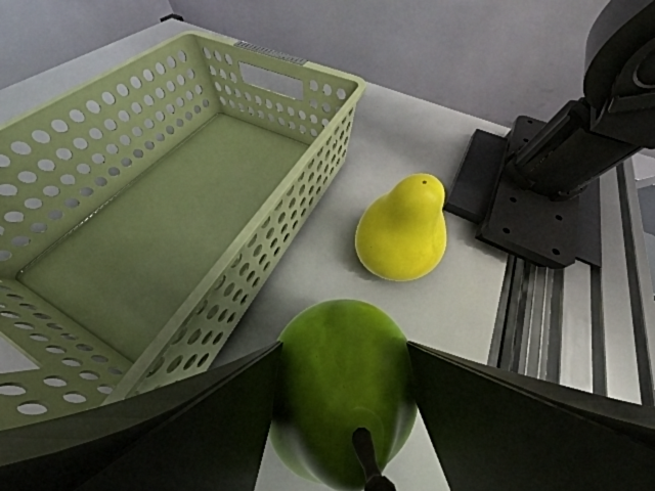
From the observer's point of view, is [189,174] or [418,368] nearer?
[418,368]

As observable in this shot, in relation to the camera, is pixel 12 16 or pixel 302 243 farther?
pixel 12 16

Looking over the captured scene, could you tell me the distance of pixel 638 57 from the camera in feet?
0.38

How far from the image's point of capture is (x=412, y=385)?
0.259 feet

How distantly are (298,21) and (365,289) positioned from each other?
0.47 metres

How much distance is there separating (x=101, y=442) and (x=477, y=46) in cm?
45.2

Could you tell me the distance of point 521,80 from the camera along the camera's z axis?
0.946ft

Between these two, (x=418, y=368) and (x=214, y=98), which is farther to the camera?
(x=214, y=98)

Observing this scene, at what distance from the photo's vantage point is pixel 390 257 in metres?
0.15

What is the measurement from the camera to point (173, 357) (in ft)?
0.35

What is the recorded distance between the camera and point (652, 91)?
12.0 centimetres

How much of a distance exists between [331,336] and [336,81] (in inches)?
8.55

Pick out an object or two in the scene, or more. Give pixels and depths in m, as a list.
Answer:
- green pear (332, 393): 0.053 m
- light green plastic basket (135, 238): 0.198 m
- yellow fruit (410, 213): 0.130 m

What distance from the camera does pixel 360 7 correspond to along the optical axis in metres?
0.31

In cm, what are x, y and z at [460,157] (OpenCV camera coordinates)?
(16.9, -11.3, 26.7)

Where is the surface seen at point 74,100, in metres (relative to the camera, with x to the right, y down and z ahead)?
(-0.206, -0.118, 0.170)

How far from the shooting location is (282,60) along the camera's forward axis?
0.654ft

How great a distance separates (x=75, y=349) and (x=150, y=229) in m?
0.11
